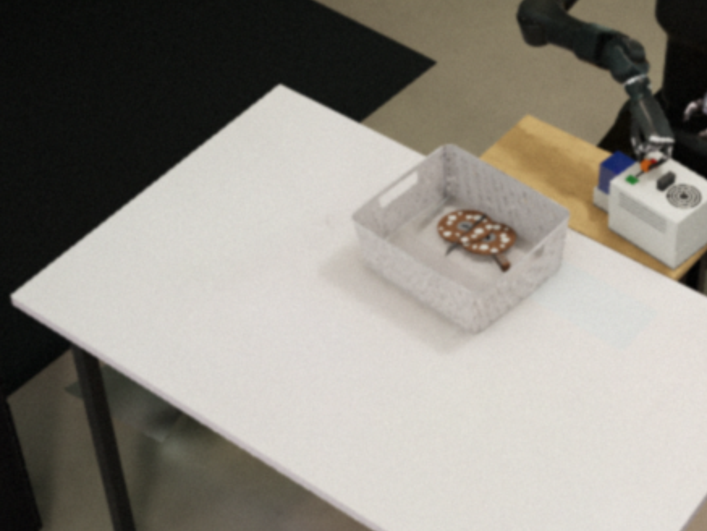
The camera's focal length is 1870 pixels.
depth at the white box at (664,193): 11.8 ft
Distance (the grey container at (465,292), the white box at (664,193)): 1.5 ft
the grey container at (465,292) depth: 11.4 ft
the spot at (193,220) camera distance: 12.5 ft
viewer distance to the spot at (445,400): 11.3 ft
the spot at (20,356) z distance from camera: 15.1 ft
